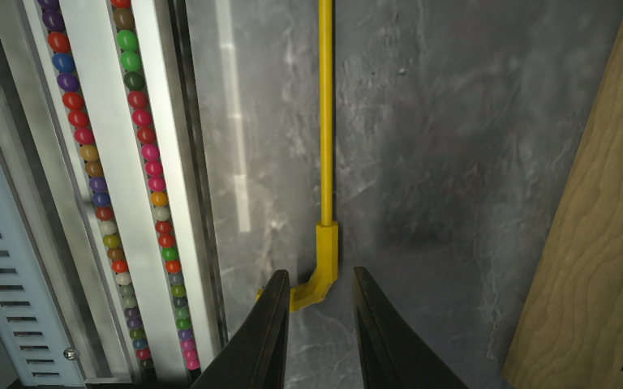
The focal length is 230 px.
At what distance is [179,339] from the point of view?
14.4cm

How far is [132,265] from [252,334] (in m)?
0.106

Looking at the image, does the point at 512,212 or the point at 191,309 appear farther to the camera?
the point at 191,309

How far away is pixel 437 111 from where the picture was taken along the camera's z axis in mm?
100

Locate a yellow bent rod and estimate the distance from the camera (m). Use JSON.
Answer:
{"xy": [313, 286], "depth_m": 0.114}

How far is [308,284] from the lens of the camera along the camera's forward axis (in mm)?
117

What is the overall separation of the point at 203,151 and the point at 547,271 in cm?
18.9

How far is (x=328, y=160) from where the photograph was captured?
0.100m

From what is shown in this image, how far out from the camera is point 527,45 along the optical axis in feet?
0.303

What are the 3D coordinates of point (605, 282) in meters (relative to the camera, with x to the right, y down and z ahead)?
(0.123, 0.037, 0.098)

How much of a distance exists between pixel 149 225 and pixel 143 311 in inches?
2.24

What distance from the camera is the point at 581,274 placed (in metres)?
0.105

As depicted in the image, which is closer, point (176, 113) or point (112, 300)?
point (176, 113)

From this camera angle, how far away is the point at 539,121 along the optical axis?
10.0 cm

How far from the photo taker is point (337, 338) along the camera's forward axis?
13.5cm

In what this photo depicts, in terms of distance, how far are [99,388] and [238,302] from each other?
120 mm

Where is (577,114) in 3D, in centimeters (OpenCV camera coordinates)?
(11.2, -3.4, 9.9)
